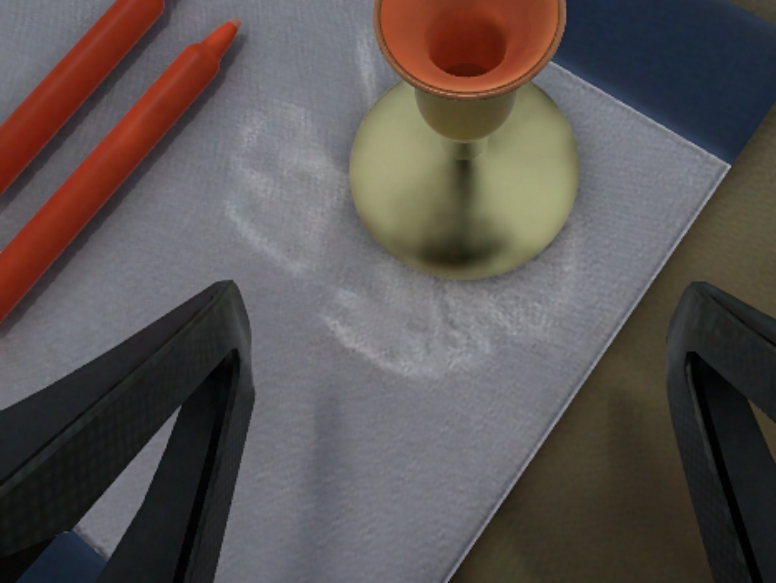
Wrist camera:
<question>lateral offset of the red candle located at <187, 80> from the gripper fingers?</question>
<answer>Around 8.1 centimeters to the left.</answer>
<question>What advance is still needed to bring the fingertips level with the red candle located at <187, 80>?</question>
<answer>About 9.8 centimeters, forward only.</answer>
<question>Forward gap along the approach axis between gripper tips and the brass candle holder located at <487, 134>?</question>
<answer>About 4.3 centimeters, forward only.</answer>
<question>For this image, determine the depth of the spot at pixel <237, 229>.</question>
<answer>Depth: 16.3 centimeters.</answer>
